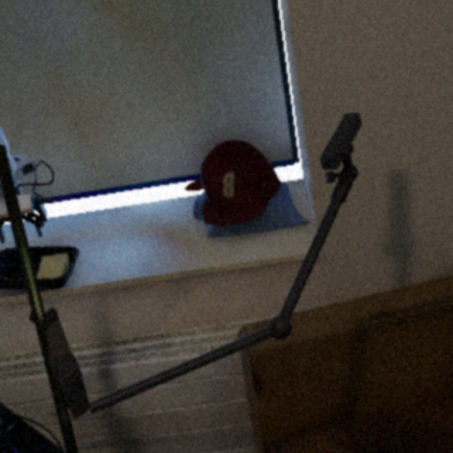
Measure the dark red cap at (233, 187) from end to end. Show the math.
True span ≈ 19.9 cm
Opposite edges: (202, 165), (265, 209)
Apparent span = √((265 − 202)² + (209 − 165)²) = 77 px
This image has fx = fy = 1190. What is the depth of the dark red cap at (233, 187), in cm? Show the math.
Distance from the camera = focal length × true span ÷ apparent span = 1190 × 19.9 ÷ 77 = 307.5 cm
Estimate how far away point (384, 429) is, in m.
2.69
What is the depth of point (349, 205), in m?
2.75
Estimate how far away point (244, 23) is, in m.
2.93
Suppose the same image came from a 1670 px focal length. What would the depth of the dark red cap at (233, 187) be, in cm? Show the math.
Distance from the camera = focal length × true span ÷ apparent span = 1670 × 19.9 ÷ 77 = 431.6 cm
